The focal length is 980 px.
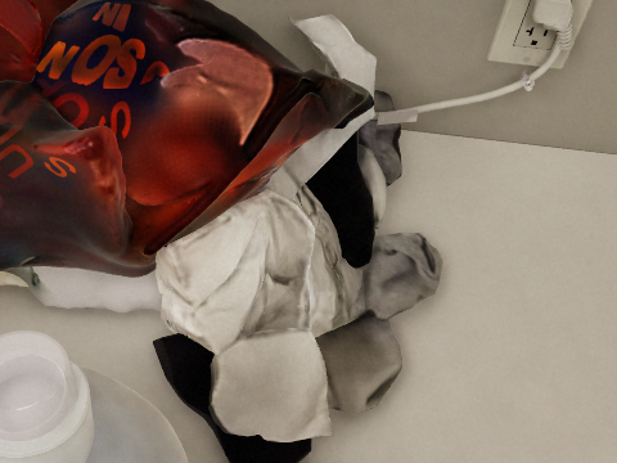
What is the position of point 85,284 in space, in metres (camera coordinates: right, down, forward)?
(-0.176, 0.042, 0.771)

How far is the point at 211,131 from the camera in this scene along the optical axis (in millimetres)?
638

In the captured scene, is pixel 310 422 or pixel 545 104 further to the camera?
pixel 545 104

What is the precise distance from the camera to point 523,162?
963 mm

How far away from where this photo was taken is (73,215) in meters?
0.627

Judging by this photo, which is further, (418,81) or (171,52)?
(418,81)

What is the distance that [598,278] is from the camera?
34.86 inches

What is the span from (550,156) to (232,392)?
1.435 ft

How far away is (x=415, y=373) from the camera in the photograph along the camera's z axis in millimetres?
802

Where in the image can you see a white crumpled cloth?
[223,260]

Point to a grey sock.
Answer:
(406, 265)

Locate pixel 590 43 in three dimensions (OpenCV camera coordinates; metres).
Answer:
(0.250, -0.167, 0.877)

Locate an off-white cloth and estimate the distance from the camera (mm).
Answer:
[265,403], 704 mm

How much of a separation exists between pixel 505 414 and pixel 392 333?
0.110 m

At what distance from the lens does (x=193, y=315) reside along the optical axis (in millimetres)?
691

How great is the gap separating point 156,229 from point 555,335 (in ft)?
1.244

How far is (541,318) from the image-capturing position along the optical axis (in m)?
0.851

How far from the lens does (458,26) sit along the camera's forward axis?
2.852 ft

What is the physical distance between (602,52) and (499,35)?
0.317 feet

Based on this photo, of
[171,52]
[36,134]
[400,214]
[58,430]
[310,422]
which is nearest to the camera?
[58,430]
